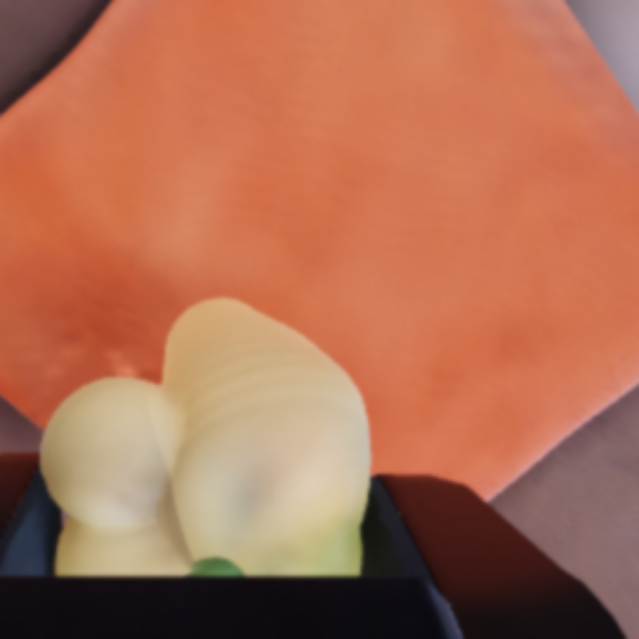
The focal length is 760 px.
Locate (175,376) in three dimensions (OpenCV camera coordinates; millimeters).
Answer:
(-22, 8, 112)

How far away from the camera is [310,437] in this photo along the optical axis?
9.7 centimetres

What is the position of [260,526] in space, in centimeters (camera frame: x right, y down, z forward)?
(-0.8, 2.6, 9.4)

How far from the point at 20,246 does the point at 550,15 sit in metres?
0.124

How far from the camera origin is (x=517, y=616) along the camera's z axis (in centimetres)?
7.7

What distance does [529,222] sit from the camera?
180mm

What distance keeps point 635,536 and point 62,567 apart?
6.76 inches

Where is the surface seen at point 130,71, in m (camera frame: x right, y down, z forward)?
(-0.040, -0.052, 0.154)

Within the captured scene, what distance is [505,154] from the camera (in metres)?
0.174

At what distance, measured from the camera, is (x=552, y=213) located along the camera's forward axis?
0.590ft

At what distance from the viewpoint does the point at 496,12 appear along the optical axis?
0.539 feet

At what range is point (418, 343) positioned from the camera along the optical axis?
7.07 inches

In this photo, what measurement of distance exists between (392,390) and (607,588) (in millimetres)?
98

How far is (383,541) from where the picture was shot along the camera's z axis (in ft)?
0.313

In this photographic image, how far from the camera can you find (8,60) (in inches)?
6.34
